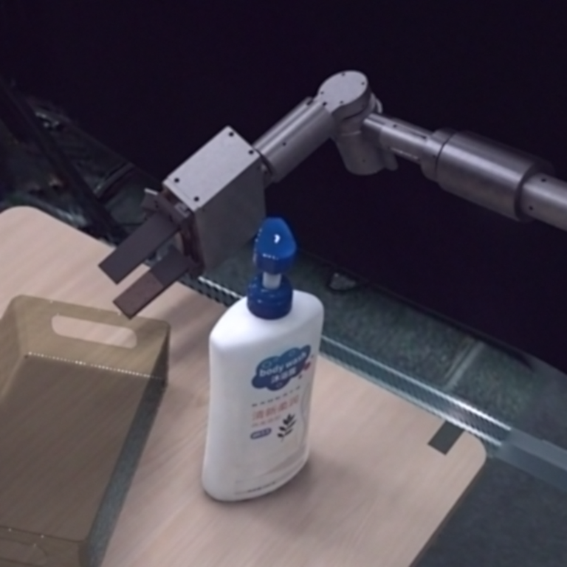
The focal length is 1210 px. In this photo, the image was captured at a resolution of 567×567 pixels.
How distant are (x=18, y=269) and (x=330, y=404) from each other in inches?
14.47

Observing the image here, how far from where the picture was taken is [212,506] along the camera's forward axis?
1.063m

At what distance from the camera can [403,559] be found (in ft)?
3.394

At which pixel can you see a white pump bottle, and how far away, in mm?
(270, 386), 980 mm

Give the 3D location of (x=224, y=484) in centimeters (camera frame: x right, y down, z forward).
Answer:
(-5.1, 17.4, 104.7)

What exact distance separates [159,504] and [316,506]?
0.138 meters

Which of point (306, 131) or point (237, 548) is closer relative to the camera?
point (237, 548)

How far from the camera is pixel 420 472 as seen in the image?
1.108 meters

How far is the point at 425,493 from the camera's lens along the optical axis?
3.577ft

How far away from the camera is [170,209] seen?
109.7 centimetres

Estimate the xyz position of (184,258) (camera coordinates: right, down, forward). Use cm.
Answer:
(-9.8, -2.4, 120.0)

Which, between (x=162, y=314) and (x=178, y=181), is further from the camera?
(x=162, y=314)

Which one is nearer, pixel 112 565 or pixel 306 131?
pixel 112 565

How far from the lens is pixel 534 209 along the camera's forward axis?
1069 mm

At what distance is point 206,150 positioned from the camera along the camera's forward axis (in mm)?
1114

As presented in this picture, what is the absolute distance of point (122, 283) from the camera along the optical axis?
127.2 cm

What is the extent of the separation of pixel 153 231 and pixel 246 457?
0.230 m

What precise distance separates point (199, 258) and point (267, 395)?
0.825ft
